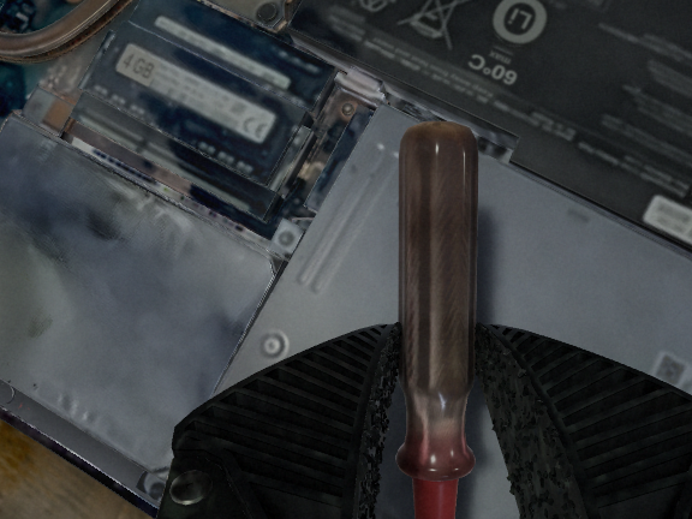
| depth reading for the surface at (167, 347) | 208 millimetres |
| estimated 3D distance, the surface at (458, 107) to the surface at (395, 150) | 21 millimetres |
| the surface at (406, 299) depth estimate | 130 millimetres |
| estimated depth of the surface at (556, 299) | 186 millimetres |
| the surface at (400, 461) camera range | 136 millimetres |
